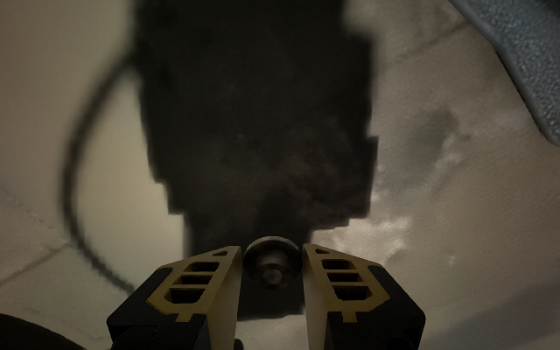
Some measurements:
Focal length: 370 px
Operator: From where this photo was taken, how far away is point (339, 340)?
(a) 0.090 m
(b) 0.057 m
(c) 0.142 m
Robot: a
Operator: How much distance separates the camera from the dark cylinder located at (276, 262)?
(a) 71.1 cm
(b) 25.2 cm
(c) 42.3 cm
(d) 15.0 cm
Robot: d
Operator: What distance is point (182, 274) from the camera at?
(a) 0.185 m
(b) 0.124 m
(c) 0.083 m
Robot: b
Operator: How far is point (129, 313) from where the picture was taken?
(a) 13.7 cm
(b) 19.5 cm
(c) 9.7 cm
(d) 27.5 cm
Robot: c
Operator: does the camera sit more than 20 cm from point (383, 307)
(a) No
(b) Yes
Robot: a
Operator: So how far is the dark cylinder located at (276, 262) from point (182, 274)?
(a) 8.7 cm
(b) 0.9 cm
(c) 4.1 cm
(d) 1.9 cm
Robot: c
